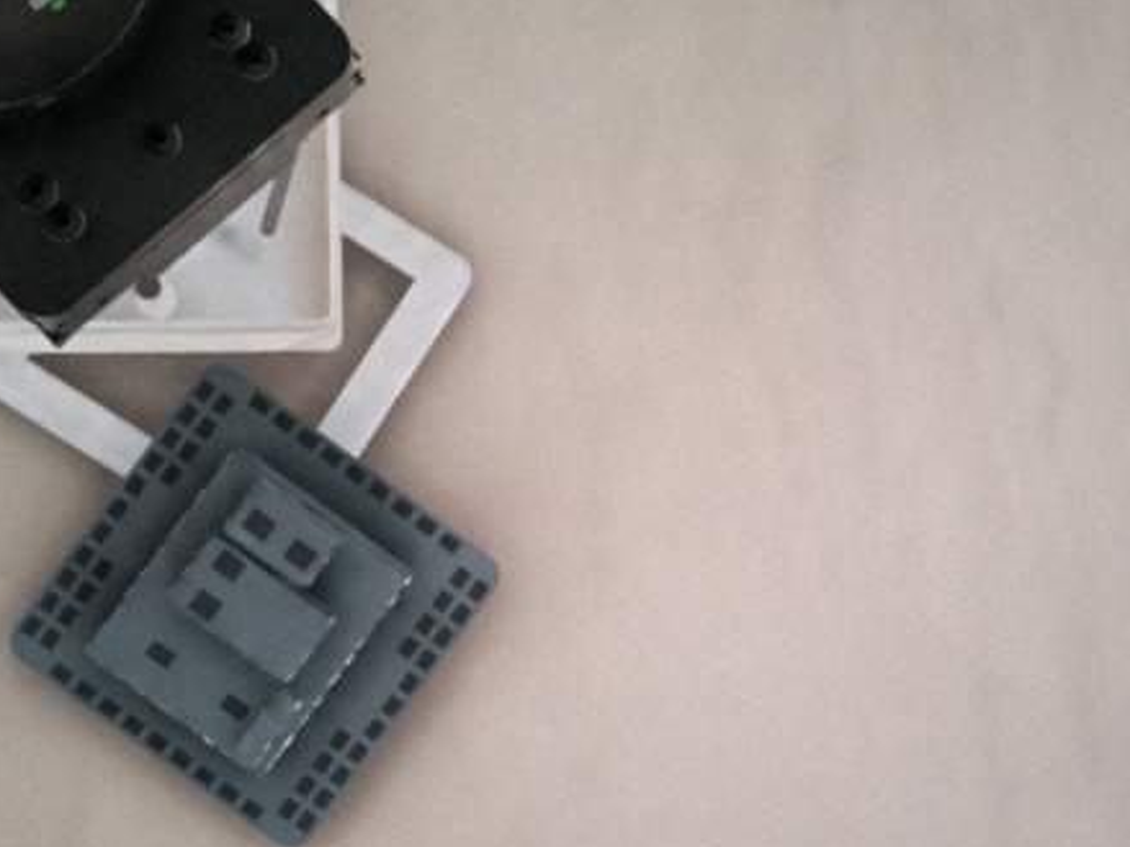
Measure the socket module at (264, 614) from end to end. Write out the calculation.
Physical size: about 8.2 cm
Edge pixels: (108, 500), (401, 715)
Size in the image = sqrt((401 - 108)^2 + (715 - 500)^2) = 363 px
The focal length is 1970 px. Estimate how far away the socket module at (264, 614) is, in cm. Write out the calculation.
Distance = focal length * physical size / size in the image = 1970 * 8.2 / 363 = 44.5 cm
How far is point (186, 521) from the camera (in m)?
0.43
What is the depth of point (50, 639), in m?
0.44
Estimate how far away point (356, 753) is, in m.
0.45
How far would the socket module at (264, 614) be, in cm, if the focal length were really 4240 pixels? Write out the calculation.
Distance = focal length * physical size / size in the image = 4240 * 8.2 / 363 = 95.8 cm
